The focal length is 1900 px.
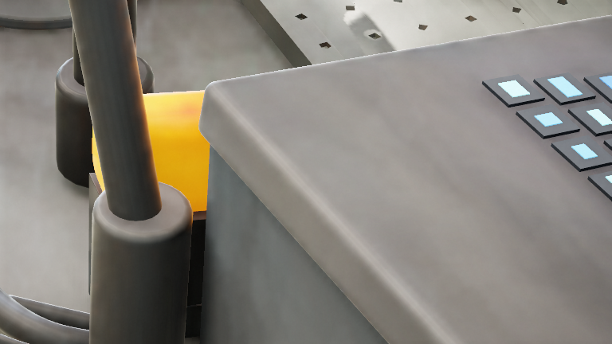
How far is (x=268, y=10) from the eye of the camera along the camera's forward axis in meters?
0.877

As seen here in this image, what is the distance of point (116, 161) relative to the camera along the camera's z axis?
62.0 centimetres

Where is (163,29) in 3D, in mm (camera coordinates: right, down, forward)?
(-66, -66, 880)

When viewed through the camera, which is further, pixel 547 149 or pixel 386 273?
pixel 547 149

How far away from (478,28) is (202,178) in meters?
0.251

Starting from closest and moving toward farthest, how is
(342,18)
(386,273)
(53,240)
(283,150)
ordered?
(386,273)
(283,150)
(53,240)
(342,18)

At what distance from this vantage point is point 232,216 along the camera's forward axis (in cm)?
62.4

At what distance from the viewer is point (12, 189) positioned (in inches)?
30.37

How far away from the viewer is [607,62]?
2.108 ft

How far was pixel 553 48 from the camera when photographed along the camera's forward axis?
2.110 ft

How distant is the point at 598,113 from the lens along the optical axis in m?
0.610

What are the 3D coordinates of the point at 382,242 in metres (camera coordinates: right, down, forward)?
(0.021, 0.020, 0.532)

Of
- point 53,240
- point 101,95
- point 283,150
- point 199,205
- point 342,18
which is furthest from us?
point 342,18

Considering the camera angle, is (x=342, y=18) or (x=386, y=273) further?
(x=342, y=18)

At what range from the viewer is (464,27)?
88.1cm

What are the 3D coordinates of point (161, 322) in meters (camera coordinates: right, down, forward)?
(-0.050, 0.052, 0.652)

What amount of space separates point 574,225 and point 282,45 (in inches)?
13.17

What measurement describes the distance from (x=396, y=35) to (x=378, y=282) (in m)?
0.361

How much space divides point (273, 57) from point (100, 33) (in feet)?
0.922

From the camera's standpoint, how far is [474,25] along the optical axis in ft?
2.900

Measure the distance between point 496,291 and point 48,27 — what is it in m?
0.397

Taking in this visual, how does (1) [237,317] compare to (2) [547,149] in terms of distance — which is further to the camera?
(1) [237,317]

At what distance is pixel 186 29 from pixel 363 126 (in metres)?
0.314
